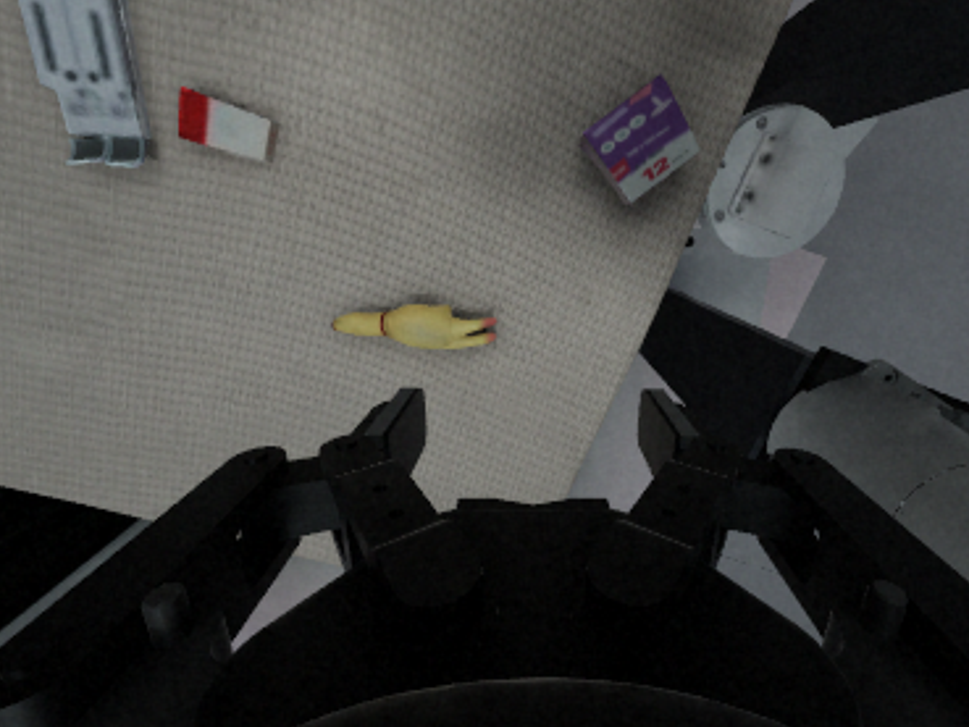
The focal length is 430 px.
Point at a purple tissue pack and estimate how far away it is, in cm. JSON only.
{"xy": [636, 153], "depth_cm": 34.0}
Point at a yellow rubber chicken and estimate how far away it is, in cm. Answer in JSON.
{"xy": [413, 329], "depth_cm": 37.8}
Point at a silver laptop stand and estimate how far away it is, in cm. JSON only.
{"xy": [82, 66], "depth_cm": 32.6}
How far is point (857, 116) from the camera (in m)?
0.689
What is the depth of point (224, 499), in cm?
8.5
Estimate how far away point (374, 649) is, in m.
0.057
